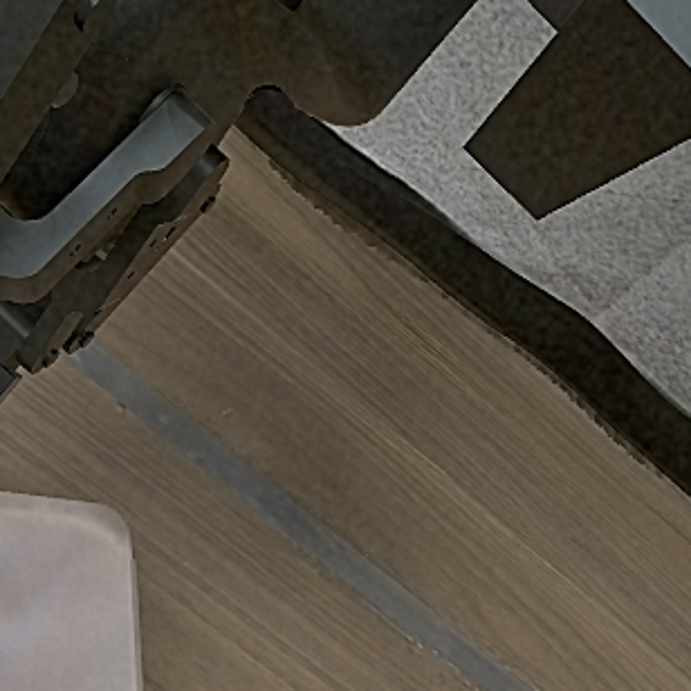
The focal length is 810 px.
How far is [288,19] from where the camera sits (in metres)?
0.14

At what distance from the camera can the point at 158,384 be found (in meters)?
0.39

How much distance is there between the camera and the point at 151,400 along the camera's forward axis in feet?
1.26

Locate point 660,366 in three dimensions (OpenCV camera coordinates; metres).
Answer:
(0.187, 0.020, 0.516)

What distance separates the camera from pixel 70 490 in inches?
12.96

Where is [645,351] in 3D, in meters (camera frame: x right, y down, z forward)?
(0.178, 0.010, 0.516)

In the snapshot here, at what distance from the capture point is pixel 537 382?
57.7 centimetres

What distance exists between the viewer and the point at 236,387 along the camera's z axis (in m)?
0.42

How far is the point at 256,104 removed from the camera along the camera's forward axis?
22.19 inches

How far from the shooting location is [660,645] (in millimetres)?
479

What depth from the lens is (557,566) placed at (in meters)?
0.47
